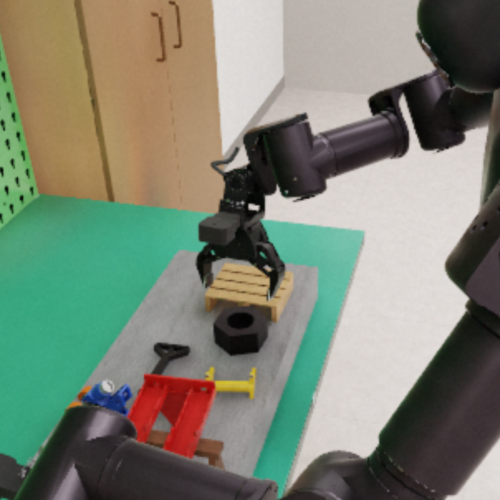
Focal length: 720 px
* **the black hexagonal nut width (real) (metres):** 0.10
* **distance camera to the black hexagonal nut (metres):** 1.27
